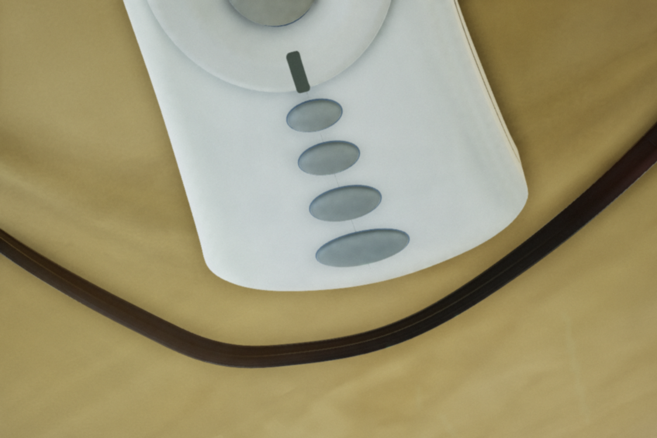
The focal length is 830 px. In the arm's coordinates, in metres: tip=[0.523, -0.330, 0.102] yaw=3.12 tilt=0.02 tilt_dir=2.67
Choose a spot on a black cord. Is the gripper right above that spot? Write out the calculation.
Black cord: at (629, 172)
Where the gripper would land: (348, 219)
Gap right in the picture ≈ 0.052 m
Gap up in the picture ≈ 0.000 m
Picture right, in the arm's axes = (cos(yaw), sin(yaw)) = (cos(3.12), sin(3.12)) = (-1.000, 0.022)
Picture up, in the arm's axes = (-sin(yaw), cos(yaw)) = (-0.022, -1.000)
Move = gap right × picture right + gap up × picture up = 0.052 × (-1.000, 0.022) + 0.000 × (-0.022, -1.000) = (-0.052, 0.001) m
Goal = tip + move = (0.523, -0.330) + (-0.052, 0.001) = (0.471, -0.329) m
Distance to move = √((-0.052)² + 0.001²) = 0.052 m
Lined up (within 0.02 m)? 0.052 ≥ 0.02, so no
